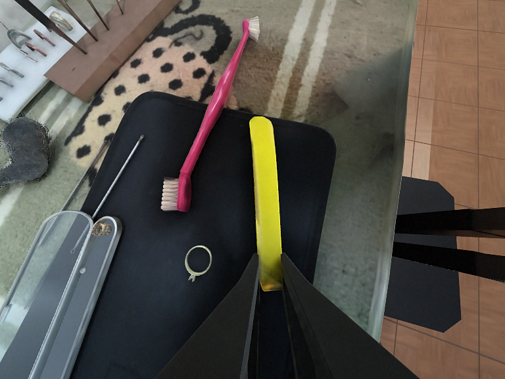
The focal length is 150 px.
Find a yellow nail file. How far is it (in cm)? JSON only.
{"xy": [267, 268], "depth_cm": 9.6}
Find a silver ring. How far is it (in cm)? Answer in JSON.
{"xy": [11, 37], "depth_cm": 18.9}
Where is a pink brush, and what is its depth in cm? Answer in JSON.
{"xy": [175, 193], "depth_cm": 12.9}
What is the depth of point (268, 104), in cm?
16.6
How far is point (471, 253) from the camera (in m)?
0.330
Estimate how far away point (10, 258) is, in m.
0.147
